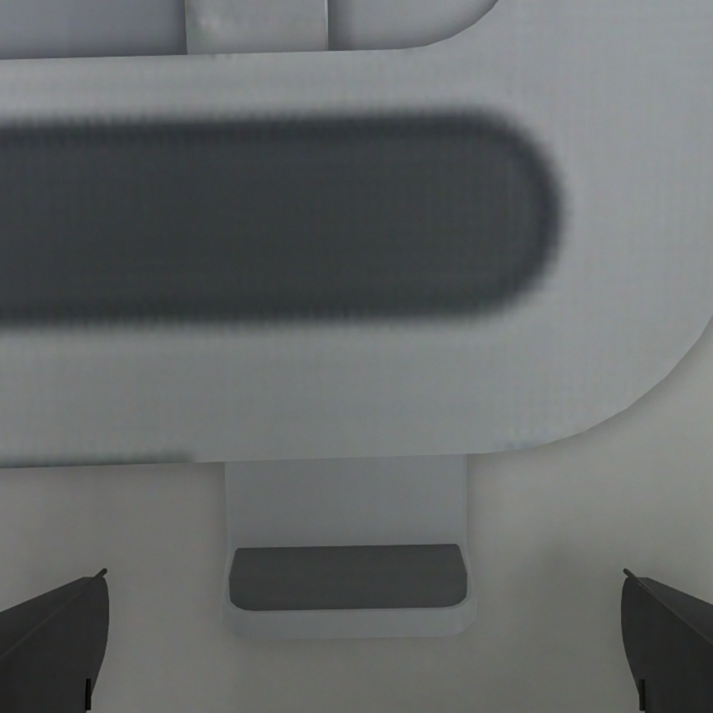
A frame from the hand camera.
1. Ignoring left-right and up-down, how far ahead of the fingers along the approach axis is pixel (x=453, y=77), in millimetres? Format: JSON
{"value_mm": 8}
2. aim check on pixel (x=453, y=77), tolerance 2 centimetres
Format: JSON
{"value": false}
